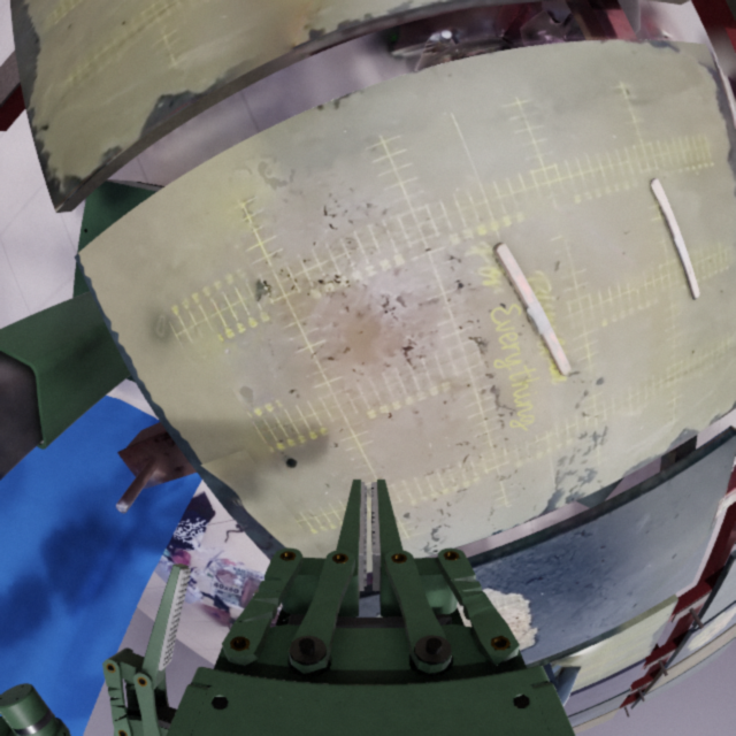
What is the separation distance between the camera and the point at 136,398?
1.325 m

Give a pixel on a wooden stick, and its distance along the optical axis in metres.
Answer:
(537, 321), 0.264 metres

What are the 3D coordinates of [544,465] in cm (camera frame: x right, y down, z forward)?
(16.8, 9.2, 32.2)

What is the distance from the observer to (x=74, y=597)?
1.992ft

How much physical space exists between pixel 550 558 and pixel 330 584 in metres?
0.390

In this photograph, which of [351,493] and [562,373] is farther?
[562,373]

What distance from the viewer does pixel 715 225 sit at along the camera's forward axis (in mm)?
229

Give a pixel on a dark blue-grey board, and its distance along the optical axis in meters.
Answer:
(574, 569), 0.395 meters

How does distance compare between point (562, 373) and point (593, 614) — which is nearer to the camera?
point (562, 373)

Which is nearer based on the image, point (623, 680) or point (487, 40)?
point (487, 40)

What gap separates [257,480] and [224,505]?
0.181ft

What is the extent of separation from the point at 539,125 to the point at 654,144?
11.5cm

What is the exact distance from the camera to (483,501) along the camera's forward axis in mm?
337

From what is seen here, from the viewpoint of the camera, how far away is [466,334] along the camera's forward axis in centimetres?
27.2

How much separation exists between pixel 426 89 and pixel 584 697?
4.970 ft

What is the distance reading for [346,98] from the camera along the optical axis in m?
0.206

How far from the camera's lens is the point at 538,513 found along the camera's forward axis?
1.139ft

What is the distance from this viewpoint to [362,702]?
64 mm

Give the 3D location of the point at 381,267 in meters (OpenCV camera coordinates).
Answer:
(0.009, -0.069, 0.253)
